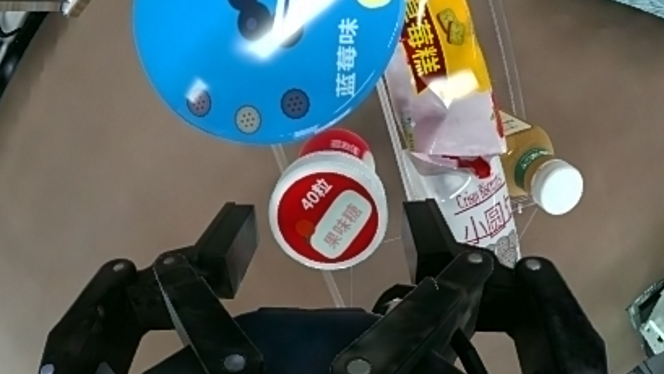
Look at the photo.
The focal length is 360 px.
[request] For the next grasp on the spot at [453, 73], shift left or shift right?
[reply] Right
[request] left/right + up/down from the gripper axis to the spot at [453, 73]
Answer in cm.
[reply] Right: 7 centimetres; up: 6 centimetres
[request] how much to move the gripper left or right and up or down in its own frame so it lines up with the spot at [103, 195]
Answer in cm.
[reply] Left: 34 centimetres; down: 8 centimetres
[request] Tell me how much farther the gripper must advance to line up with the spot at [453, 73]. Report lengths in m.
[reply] 0.04 metres
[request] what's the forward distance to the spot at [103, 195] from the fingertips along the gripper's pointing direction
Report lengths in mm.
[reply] 225 millimetres
